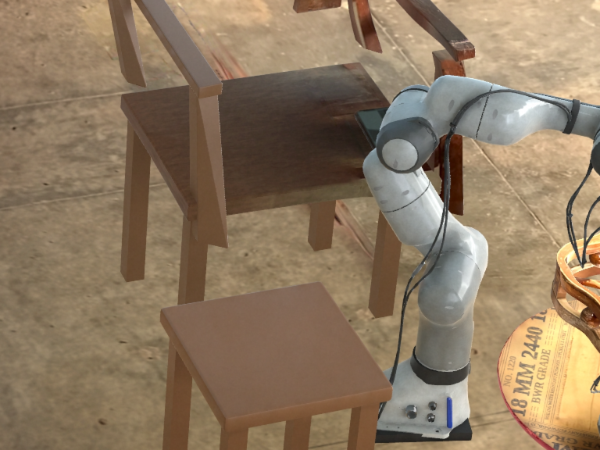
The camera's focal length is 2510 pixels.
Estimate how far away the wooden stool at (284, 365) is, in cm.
478.1
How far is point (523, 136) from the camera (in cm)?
468.3
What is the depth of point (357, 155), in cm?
507.2
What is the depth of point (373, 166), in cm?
475.6
